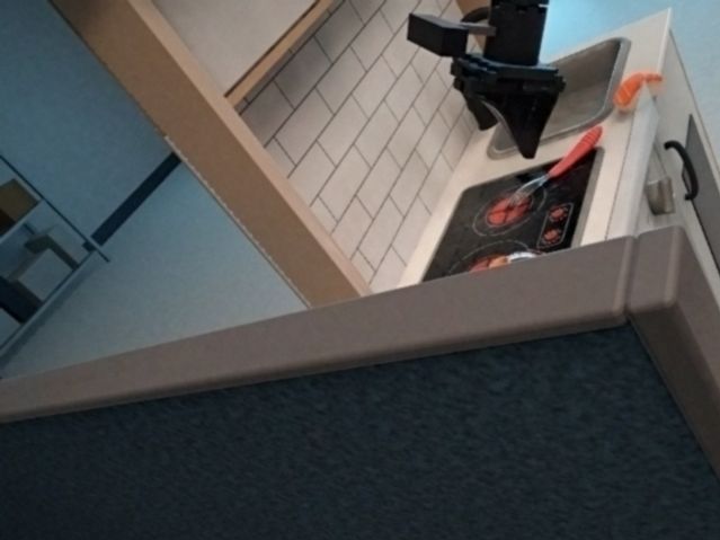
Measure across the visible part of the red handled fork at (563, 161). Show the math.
Real span ≈ 13.5 cm
Edge pixels: (511, 206), (602, 129)
Span in the image = √((602 - 511)² + (206 - 129)²) = 119 px
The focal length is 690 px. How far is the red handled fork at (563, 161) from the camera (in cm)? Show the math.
Distance from the camera = focal length · real span / span in the image = 690 · 13.5 / 119 = 78.3 cm
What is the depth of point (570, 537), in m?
0.400
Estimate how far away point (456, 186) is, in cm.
91.9
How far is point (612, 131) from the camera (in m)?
0.806
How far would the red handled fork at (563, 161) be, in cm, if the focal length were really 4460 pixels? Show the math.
Distance from the camera = focal length · real span / span in the image = 4460 · 13.5 / 119 = 506.0 cm
